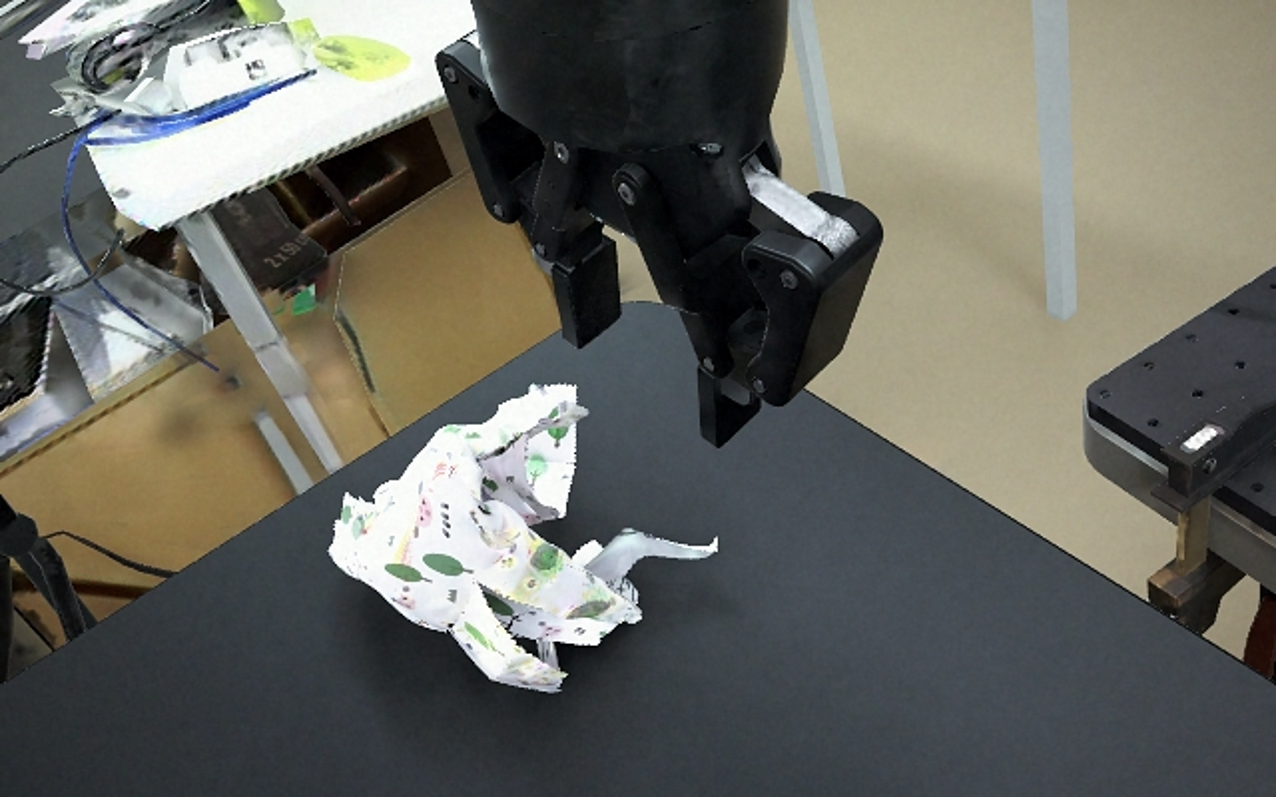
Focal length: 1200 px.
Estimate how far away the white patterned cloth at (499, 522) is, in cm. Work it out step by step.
Physical size ≈ 12.6 cm
Endpoints: (427, 444), (604, 635)
Apparent size = √((604 − 427)² + (635 − 444)²) = 260 px
Depth = focal length × physical size ÷ apparent size = 1200 × 12.6 ÷ 260 = 58.2 cm
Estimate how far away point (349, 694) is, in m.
0.599
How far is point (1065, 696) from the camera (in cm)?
50.0
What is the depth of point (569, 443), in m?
0.648
